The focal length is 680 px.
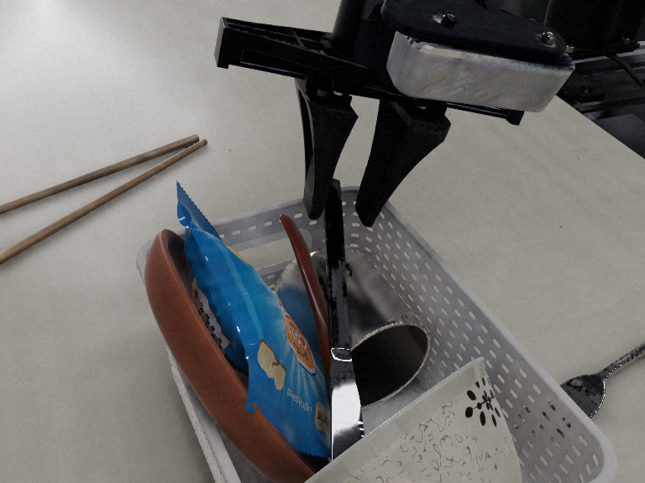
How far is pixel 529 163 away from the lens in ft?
1.972

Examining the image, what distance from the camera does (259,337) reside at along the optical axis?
11.21 inches

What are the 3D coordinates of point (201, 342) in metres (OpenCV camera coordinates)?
(-0.047, 0.039, 0.263)

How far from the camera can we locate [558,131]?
0.645m

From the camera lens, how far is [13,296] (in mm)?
456

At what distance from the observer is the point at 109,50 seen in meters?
0.751

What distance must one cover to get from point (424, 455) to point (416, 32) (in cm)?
15.5

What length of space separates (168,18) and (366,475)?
0.709 meters

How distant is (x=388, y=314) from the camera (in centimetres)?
35.9

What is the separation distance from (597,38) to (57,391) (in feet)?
1.985

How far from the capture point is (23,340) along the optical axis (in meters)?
0.427

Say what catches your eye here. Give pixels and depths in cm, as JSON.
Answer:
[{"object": "white basket", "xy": [410, 394], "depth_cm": 40.1}, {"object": "brown wooden chopstick", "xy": [19, 249], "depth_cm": 48.5}, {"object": "brown wooden spoon", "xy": [306, 262], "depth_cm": 36.3}, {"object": "silver metal knife", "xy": [345, 407], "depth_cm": 32.8}]

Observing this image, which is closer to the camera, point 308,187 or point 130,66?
point 308,187

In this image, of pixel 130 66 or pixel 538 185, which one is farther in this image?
pixel 130 66

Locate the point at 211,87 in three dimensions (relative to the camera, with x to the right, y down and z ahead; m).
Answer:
(-0.113, -0.156, 0.692)

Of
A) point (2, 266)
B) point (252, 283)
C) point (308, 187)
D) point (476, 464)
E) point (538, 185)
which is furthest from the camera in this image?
point (538, 185)

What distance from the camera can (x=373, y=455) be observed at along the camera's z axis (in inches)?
9.68

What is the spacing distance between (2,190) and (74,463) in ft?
0.897
